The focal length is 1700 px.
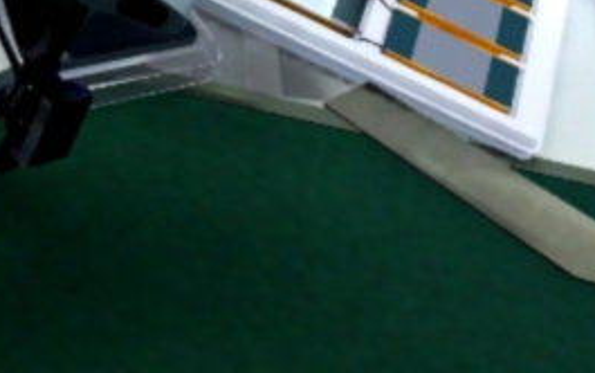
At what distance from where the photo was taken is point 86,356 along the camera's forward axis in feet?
3.694

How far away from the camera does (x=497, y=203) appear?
1.387 m

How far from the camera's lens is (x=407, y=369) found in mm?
1232

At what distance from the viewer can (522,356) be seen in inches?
50.71

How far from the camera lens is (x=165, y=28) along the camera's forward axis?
100.3 centimetres

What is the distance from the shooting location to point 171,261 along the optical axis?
1211 millimetres

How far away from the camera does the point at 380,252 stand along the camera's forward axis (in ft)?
4.269

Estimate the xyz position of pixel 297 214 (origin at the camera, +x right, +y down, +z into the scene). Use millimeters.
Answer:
(0, 21, 1293)

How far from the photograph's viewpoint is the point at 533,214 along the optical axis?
1.395 meters

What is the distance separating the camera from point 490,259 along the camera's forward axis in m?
1.345

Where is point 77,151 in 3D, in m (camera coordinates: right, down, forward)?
(-0.161, -0.026, 1.245)

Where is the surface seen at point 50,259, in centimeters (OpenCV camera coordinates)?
(-17.0, 5.0, 116.8)

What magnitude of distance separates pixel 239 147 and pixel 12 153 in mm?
267
